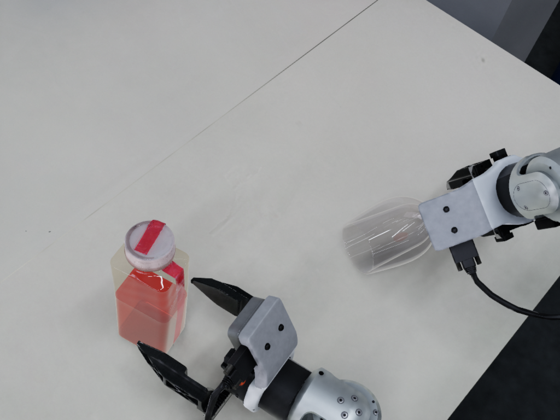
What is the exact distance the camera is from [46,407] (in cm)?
67.5

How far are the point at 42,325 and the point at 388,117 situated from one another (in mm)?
460

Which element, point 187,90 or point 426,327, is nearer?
point 426,327

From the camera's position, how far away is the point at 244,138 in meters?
0.871

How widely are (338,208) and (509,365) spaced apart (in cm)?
92.5

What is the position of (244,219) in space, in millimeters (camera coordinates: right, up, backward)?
(-38, -10, -811)

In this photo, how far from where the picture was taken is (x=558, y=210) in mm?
619

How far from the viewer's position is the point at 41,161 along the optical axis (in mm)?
816

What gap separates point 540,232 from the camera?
85.5 cm

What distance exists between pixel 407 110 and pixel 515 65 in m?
0.181

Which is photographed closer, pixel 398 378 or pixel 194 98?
pixel 398 378

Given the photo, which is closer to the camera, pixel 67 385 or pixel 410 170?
pixel 67 385

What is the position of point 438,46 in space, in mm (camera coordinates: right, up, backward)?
(206, 213, -999)

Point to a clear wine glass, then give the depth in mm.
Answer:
[387, 235], 748 mm

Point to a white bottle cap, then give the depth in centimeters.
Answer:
(158, 232), 59.9 centimeters

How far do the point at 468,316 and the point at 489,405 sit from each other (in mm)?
840

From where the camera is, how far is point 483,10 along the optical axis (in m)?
1.071

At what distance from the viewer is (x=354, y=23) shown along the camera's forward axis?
1001 mm

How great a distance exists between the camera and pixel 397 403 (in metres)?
0.722
